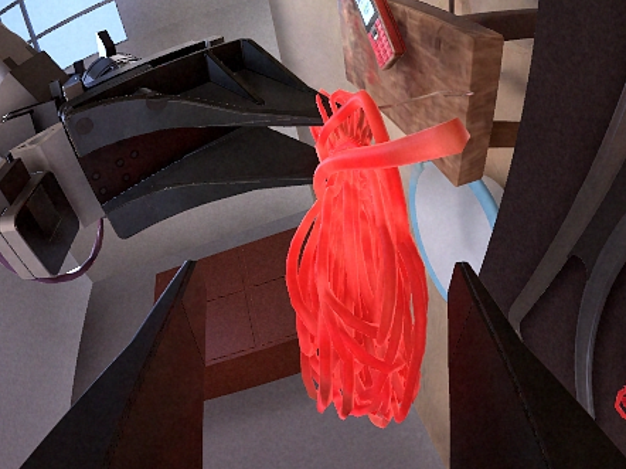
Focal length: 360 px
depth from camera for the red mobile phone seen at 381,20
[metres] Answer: I'd say 0.346 m.
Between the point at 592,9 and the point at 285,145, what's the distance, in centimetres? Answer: Best guess: 16.5 cm.
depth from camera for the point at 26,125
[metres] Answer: Close to 0.176 m.
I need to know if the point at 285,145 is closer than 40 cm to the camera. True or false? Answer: True
